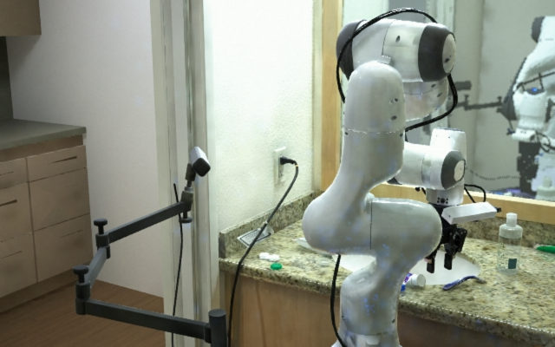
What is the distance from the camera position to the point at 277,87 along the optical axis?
2.109 meters

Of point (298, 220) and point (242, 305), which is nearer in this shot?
point (242, 305)

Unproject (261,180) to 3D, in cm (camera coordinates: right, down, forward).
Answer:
(-4.9, 2.0, 209.0)

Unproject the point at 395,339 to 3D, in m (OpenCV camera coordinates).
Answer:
(0.220, 0.311, 1.273)

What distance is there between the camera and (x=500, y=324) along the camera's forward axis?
1.534m

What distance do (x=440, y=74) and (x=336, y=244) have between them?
351mm

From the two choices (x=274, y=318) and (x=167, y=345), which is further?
(x=167, y=345)

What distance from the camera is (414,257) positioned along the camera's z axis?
48.06 inches

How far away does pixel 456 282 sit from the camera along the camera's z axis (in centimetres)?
172.2

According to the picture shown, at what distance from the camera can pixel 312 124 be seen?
2.331 meters

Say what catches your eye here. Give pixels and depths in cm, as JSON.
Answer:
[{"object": "power cord", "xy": [291, 161], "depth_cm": 213.1}, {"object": "clear bottle", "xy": [506, 236], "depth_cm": 178.3}]

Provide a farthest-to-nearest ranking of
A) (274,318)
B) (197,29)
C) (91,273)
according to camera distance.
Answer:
1. (274,318)
2. (197,29)
3. (91,273)

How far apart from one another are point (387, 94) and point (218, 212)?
88.2 cm

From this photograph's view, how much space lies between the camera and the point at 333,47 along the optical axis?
2220 millimetres

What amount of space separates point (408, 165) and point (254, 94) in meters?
0.641

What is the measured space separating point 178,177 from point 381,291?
809 millimetres

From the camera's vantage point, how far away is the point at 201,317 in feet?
6.411

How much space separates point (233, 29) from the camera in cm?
187.5
